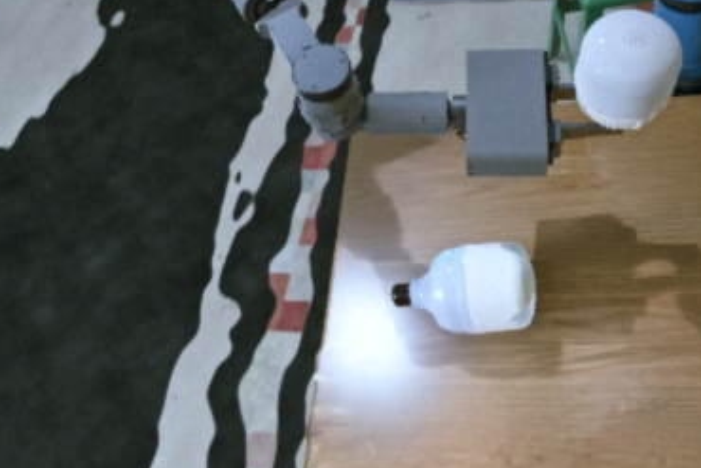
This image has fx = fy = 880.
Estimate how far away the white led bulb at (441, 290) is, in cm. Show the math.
Real span ≈ 15.9 cm
Edge pixels: (390, 294), (536, 284)
Apparent span = √((536 − 390)² + (294 − 284)²) = 146 px
Distance from the camera = focal length × real span / apparent span = 880 × 15.9 / 146 = 95.8 cm
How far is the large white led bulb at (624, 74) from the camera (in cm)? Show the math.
Real span ≈ 11.9 cm
Edge pixels: (606, 128), (646, 11)
Apparent span = √((646 − 606)² + (128 − 11)²) = 124 px
Distance from the camera = focal length × real span / apparent span = 880 × 11.9 / 124 = 84.5 cm
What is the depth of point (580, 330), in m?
0.956
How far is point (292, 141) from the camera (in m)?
2.258
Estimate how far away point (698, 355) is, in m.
0.918
